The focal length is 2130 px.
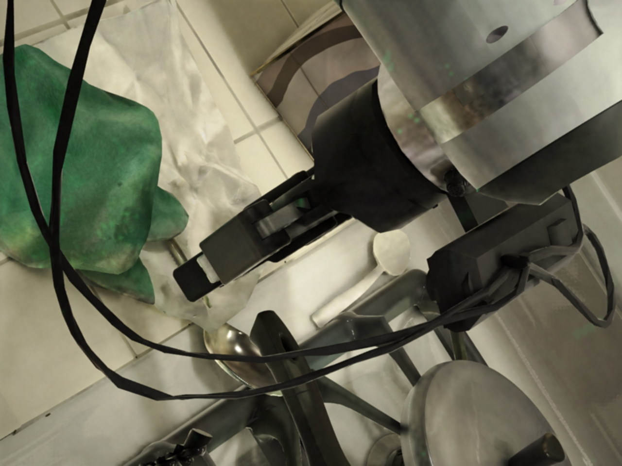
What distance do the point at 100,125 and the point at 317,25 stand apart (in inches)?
9.08

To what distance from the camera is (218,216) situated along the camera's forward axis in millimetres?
1273

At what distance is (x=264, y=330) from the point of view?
1146 millimetres

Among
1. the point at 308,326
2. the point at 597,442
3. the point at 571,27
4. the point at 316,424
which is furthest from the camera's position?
the point at 597,442

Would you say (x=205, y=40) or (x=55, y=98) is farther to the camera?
(x=205, y=40)

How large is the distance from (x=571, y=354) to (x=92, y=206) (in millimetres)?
447

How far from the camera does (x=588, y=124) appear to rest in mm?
947

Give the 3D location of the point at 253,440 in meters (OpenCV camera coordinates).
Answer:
(-0.034, 0.122, 1.253)

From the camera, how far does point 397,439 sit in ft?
4.477

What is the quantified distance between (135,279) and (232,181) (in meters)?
0.139

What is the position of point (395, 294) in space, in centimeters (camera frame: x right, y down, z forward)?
(5.5, 4.0, 139.1)

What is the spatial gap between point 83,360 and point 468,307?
0.215 meters

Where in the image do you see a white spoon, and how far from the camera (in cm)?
[391,250], 142.5 cm

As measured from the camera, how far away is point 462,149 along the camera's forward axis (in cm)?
96.8

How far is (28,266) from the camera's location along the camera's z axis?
113.3 cm

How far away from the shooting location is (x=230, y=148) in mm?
1315

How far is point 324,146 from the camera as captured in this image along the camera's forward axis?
111.6cm
